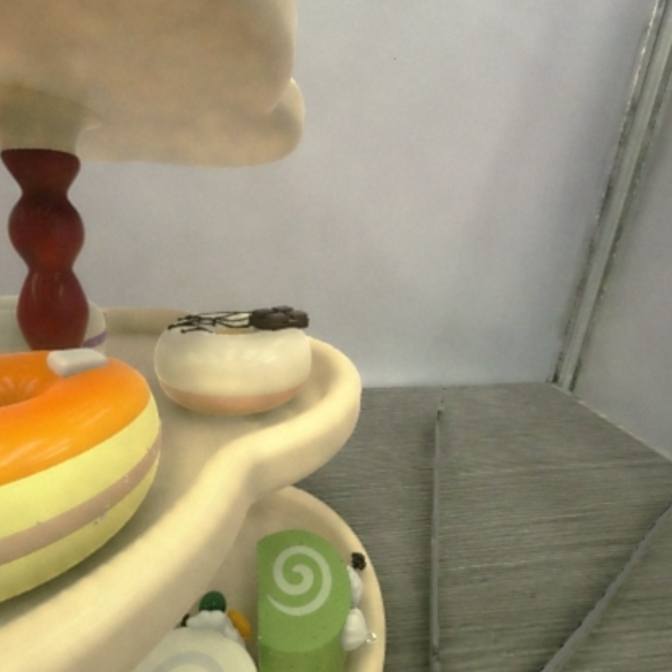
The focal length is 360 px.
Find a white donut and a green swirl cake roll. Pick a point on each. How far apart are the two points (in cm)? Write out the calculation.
White donut: pixel (246, 377), depth: about 13.2 cm
Green swirl cake roll: pixel (289, 625), depth: about 15.9 cm
Offset across the image: about 11.4 cm
Depth offset = 15.9 - 13.2 = 2.7 cm
Total distance = sqrt(offset across the image^2 + depth offset^2) = sqrt(11.4^2 + 2.7^2) = 11.7 cm
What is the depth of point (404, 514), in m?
0.266
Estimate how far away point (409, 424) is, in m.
0.374
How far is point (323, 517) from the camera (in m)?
0.238
